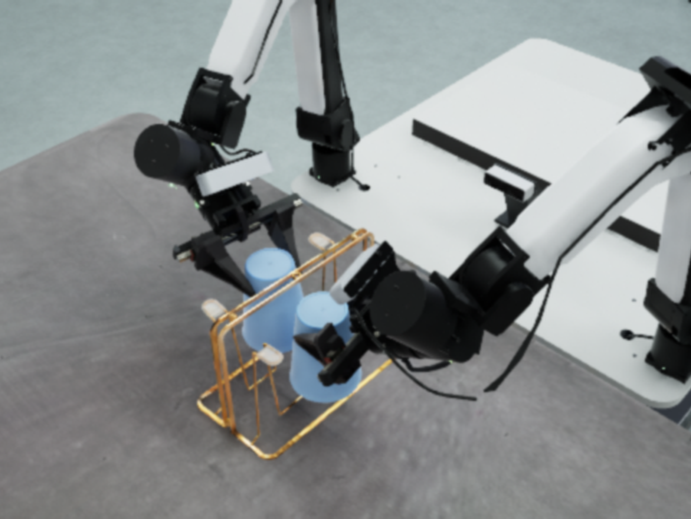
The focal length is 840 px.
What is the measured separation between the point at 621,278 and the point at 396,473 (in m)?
0.46

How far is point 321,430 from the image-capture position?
3.198 feet

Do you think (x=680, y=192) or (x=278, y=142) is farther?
(x=278, y=142)

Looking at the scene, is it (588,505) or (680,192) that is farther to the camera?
(588,505)

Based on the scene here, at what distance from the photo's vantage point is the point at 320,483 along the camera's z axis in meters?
0.92

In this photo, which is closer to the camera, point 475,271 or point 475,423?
point 475,271

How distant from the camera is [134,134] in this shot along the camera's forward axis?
145.5 centimetres

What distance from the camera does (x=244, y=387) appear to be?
3.364ft

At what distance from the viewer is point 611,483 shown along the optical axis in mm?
915

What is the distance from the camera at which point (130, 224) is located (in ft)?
4.16

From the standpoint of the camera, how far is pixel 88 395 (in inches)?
40.09

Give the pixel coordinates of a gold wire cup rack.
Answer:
(274, 358)

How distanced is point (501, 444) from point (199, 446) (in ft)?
1.13

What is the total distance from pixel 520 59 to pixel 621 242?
0.57 m

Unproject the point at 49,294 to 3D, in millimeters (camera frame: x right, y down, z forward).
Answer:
(-404, 48, 1153)

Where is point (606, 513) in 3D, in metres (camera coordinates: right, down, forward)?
(0.277, 0.270, 0.887)

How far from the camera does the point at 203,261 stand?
0.97 meters

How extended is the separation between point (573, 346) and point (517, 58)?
0.78 meters
